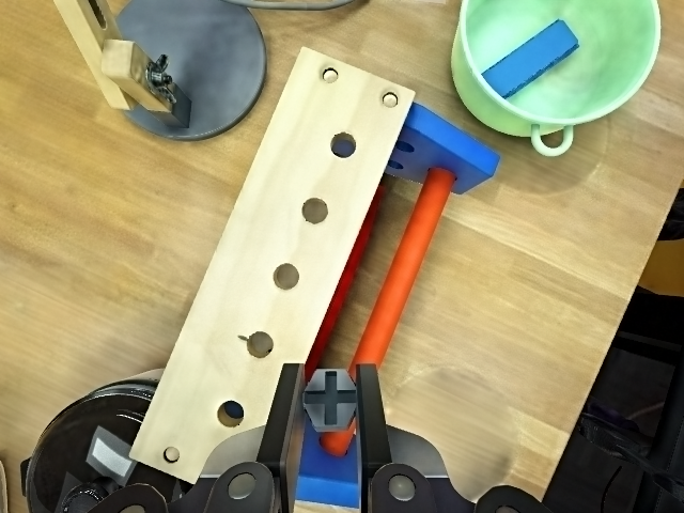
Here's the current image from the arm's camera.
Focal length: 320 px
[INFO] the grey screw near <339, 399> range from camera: 4 inches
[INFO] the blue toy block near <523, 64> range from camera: 11 inches
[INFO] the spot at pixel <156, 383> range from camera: 10 inches
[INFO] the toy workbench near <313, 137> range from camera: 7 inches
